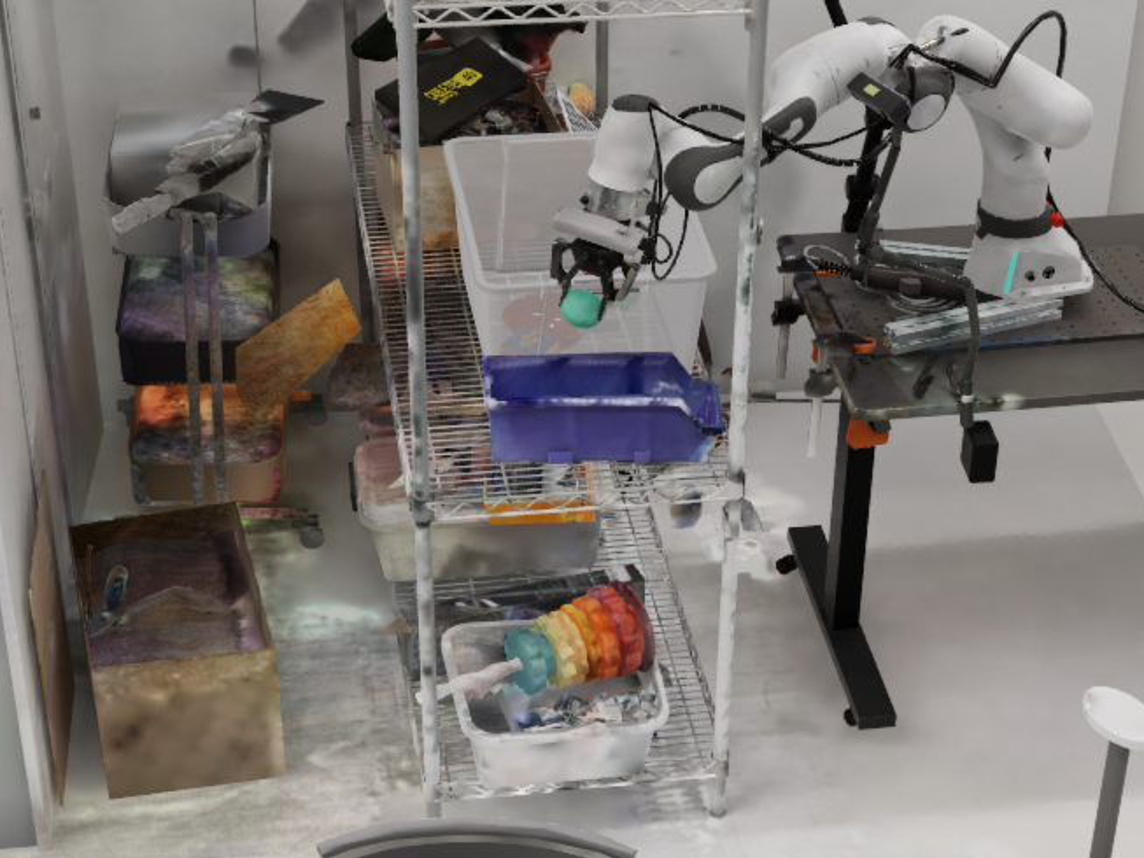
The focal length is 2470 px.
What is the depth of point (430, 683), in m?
4.03
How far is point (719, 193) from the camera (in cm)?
367.9
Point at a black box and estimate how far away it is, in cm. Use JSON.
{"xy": [445, 86], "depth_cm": 445.8}
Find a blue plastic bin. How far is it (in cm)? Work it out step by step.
Pixel: (629, 426)
Edges: (485, 409), (721, 406)
Span in the image = sqrt((721 - 485)**2 + (409 - 406)**2) = 236 px
True span ~ 39.6 cm
Distance from the camera = focal length * true span / span in the image = 2470 * 39.6 / 236 = 414.5 cm
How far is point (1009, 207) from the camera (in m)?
4.16
